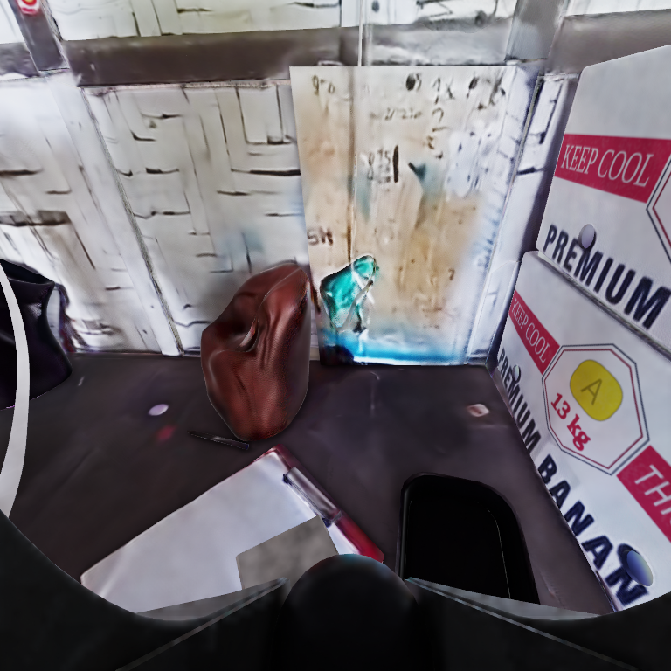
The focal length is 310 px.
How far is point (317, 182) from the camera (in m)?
0.47
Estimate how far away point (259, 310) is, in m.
0.48
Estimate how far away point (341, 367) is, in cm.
67.3
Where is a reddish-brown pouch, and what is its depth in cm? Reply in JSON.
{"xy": [256, 399], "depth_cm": 47.8}
